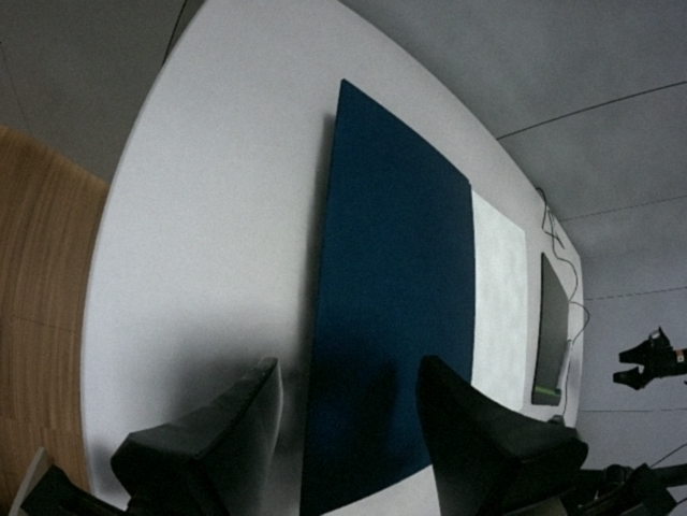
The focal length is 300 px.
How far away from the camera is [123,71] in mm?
274

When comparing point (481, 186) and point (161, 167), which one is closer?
point (161, 167)

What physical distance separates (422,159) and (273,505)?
0.212 meters

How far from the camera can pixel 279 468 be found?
4.68 inches

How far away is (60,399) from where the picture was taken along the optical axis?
1.562 feet

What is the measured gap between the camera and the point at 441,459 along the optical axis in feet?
0.249

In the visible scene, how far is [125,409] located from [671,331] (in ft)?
4.133

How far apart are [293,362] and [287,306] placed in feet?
0.086

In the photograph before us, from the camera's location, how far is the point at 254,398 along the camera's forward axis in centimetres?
8.0

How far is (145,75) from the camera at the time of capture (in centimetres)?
28.0

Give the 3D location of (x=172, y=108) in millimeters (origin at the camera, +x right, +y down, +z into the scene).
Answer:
(-76, -67, 109)

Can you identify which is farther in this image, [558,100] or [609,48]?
[558,100]

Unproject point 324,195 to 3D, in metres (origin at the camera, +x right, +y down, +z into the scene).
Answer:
(-0.010, -0.033, 0.158)

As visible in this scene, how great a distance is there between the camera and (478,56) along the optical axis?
24.2cm

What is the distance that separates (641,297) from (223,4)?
4.066ft

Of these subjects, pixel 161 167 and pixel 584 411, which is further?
pixel 584 411

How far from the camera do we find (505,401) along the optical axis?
242 millimetres
